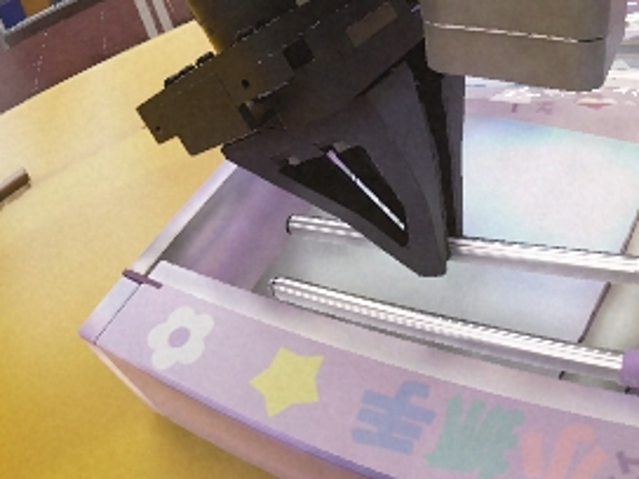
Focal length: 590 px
Operator: Distance, the packed back scratcher located at (635, 76) to the spot at pixel (292, 273)?
A) 12.0 centimetres B) 17.9 centimetres C) 26.7 centimetres D) 8.1 centimetres
Robot: B
Operator: From where this photo was taken, how far away is the spot at pixel (341, 69)?
A) 6.3 centimetres B) 13.3 centimetres C) 9.2 centimetres
Robot: B
Operator: Let me know the depth of the spot at pixel (330, 334).
A) 22.0 centimetres B) 31.0 centimetres C) 15.6 centimetres D) 43.8 centimetres
Robot: C
Operator: What's the depth of the spot at pixel (292, 273) in this frame?
A) 9.4 centimetres B) 15.3 centimetres C) 24.8 centimetres
Robot: C
Operator: What's the range from the camera to the packed back scratcher located at (635, 76)?
A) 16.3 centimetres B) 11.4 centimetres C) 23.2 centimetres D) 8.0 centimetres
Robot: C
Operator: Who's closer to the camera, the spot at pixel (301, 301) or the spot at pixel (454, 118)?
A) the spot at pixel (454, 118) B) the spot at pixel (301, 301)
Robot: A
Operator: What is the distance between the camera and the spot at pixel (527, 289)?
A) 20.7 centimetres B) 4.6 centimetres C) 44.1 centimetres D) 9.7 centimetres
Robot: A
Operator: How far is the spot at pixel (595, 297) from the spot at pixel (341, 69)?
A) 12.9 centimetres B) 18.2 centimetres
Robot: A
